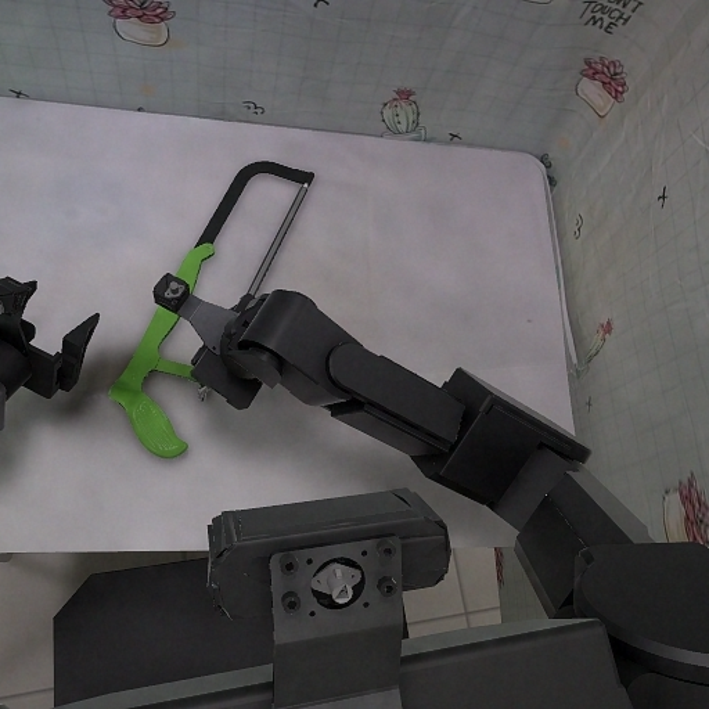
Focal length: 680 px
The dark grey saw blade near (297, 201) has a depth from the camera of 37.6 inches.
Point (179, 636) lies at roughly 46.3 inches from the camera.
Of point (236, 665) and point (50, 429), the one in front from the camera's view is point (50, 429).
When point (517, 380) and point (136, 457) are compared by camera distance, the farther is point (517, 380).
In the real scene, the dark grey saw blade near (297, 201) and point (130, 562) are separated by 35.3 inches, point to point.
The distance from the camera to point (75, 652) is 44.8 inches.
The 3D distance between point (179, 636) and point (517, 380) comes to 28.8 inches.
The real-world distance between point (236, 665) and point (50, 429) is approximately 24.1 inches.
